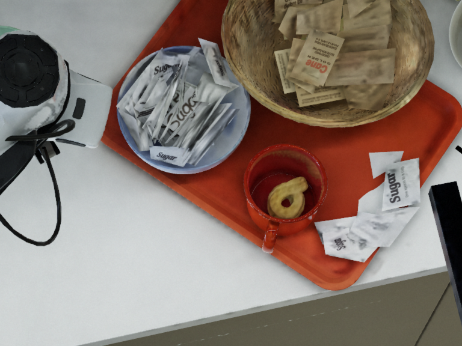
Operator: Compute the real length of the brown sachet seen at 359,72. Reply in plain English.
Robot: Somewhere around 0.07 m.
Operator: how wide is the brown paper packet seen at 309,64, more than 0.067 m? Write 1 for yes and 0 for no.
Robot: 0
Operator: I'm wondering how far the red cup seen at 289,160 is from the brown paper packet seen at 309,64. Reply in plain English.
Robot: ~0.11 m
